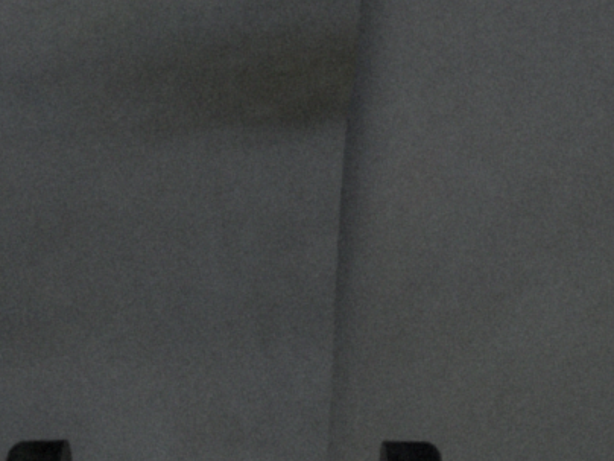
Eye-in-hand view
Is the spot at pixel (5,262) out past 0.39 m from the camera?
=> Nope
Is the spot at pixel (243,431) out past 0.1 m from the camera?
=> Yep
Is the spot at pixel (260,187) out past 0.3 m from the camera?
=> Nope
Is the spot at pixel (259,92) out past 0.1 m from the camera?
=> Yep
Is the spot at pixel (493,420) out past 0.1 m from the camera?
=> Yep
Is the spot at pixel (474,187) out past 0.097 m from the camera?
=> Yep
